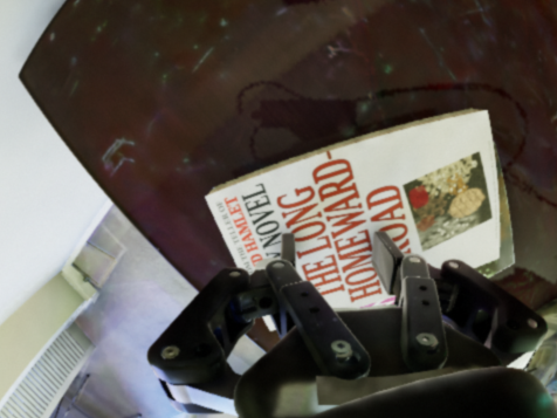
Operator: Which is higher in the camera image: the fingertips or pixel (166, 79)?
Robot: Pixel (166, 79) is higher in the camera image.
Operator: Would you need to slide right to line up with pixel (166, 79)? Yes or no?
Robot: no
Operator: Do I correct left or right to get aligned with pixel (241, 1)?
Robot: Should be left.
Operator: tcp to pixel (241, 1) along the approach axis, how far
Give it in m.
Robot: 0.044 meters forward.
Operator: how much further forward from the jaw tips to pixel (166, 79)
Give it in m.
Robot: About 0.047 meters, forward only.
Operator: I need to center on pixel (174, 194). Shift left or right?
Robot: Left, judging by the image.
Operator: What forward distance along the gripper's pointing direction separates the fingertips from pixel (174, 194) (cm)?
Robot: Pixel (174, 194): 4.9 centimeters.
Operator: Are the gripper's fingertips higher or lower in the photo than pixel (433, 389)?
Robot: The gripper's fingertips are higher in the photo.
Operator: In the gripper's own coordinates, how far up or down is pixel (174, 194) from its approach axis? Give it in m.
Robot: Move 0.022 meters up.
